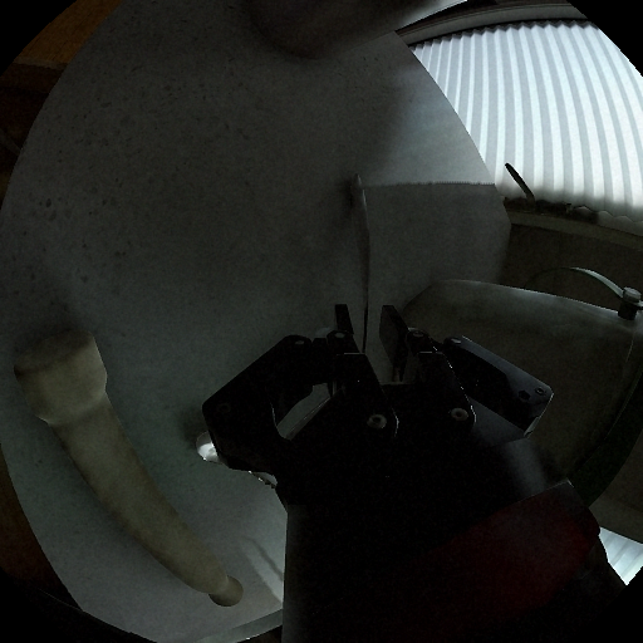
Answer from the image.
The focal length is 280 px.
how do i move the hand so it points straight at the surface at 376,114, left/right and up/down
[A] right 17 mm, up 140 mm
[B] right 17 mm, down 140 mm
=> A
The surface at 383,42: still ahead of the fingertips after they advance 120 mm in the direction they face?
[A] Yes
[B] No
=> B
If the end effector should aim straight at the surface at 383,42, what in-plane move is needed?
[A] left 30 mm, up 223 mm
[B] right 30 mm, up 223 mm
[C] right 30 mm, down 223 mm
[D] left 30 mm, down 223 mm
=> B
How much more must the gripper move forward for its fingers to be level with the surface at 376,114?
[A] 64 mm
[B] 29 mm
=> A
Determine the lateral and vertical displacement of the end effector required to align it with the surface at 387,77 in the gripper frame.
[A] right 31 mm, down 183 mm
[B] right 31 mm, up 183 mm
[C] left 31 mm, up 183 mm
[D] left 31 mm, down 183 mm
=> B
